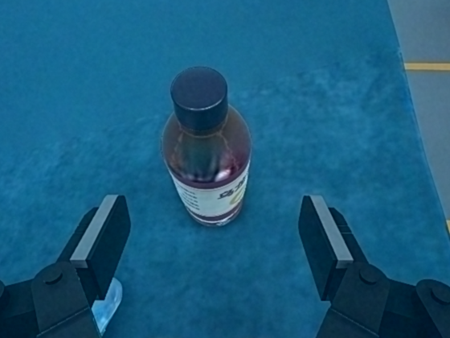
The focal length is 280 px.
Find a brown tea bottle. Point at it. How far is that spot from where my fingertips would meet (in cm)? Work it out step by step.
Where the fingertips would meet: pixel (214, 205), depth ≈ 13.3 cm
Brown tea bottle: pixel (214, 188), depth ≈ 19.6 cm
Forward = object depth - fingertip depth = 19.6 - 13.3 = 6.3 cm
Right of the fingertips ≈ -0.1 cm
Down from the fingertips ≈ -0.2 cm
Distance = √(forward² + right² + down²) = √(6.3² + (-0.1)² + (-0.2)²) = 6.3 cm
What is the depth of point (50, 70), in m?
0.404
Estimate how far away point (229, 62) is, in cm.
40.7
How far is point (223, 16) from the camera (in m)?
0.449
